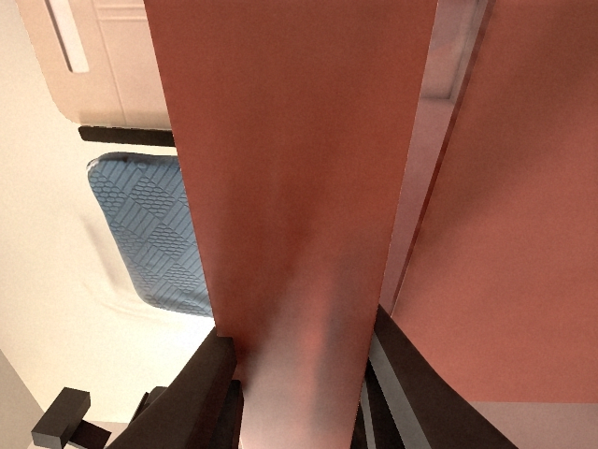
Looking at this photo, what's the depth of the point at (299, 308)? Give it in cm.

6.7 cm

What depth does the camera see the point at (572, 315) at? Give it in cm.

9.8 cm

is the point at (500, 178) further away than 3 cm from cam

yes

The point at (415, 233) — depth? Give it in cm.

8.0 cm

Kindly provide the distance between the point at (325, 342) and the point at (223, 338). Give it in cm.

2.2 cm

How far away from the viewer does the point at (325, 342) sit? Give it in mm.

73 mm

